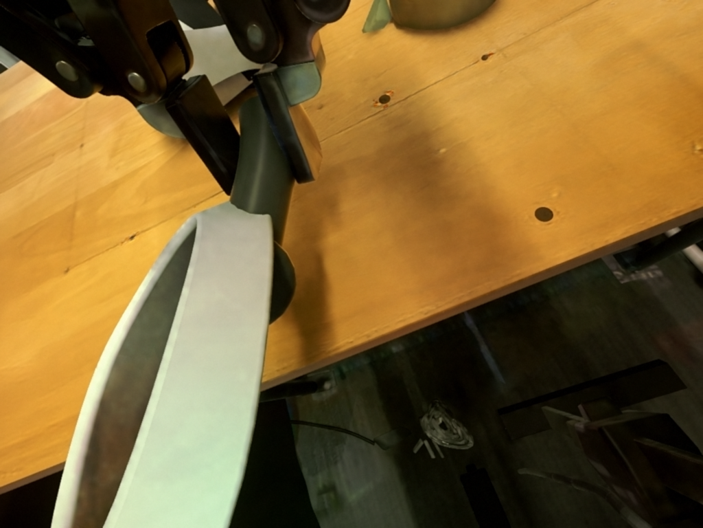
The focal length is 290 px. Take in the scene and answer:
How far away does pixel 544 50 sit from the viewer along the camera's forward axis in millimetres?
180

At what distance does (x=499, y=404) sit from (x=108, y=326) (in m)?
0.947

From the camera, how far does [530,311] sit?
0.894 m

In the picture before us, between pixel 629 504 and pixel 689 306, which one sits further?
pixel 689 306

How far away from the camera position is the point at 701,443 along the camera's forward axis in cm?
69.6

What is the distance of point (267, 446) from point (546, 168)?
939 mm

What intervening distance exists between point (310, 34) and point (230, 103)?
8.58 inches

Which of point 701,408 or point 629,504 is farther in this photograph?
point 701,408

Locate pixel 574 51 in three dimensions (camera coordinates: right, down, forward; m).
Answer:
(0.134, -0.128, 0.173)

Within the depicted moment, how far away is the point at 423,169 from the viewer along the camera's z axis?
175 millimetres

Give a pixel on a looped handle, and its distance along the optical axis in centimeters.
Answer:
(222, 309), 6.9 centimeters

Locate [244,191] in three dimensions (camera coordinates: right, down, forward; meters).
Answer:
(-0.037, -0.025, 0.098)

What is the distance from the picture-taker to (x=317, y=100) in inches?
8.79

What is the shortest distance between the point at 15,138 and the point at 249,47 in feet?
1.614

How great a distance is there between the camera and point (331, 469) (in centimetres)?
90.2

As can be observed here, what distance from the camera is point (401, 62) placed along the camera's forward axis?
0.693 ft

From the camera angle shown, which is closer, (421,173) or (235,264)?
(235,264)

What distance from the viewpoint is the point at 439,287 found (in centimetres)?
14.9
